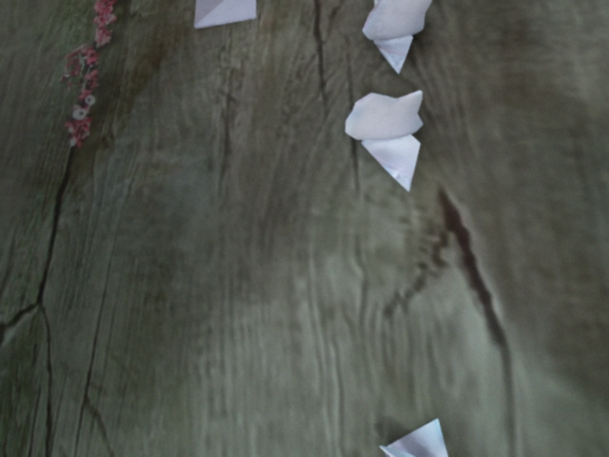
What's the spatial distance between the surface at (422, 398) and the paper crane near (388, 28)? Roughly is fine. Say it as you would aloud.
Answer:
Twenty-one centimetres
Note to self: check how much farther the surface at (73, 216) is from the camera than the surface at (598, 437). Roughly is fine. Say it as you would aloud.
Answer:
Nine centimetres
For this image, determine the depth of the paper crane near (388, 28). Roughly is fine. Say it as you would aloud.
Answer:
Twenty-seven centimetres
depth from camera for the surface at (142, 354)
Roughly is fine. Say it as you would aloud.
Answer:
Twenty-three centimetres
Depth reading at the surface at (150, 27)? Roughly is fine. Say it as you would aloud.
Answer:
Thirty-two centimetres
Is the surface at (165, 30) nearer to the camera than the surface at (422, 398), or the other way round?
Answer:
The surface at (422, 398)
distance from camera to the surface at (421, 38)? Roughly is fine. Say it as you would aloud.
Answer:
Twenty-seven centimetres
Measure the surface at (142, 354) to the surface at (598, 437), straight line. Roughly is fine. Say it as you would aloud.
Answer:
Twenty-one centimetres
